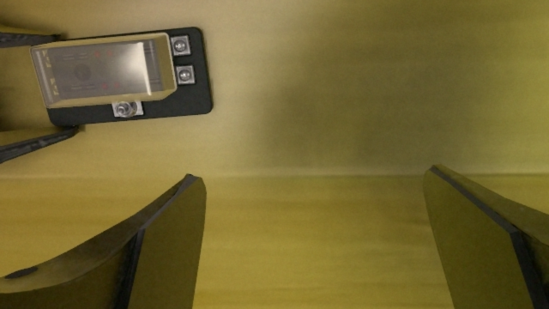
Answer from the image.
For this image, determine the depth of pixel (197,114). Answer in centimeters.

Somewhere near 25.1cm.

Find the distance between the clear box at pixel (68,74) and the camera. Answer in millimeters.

213mm or so.

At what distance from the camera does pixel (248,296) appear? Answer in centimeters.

Around 30.3cm.

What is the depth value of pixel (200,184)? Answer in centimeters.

Depth: 15.0cm.

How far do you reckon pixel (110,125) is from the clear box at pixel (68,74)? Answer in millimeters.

54mm or so.

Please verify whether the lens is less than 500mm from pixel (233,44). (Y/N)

Y

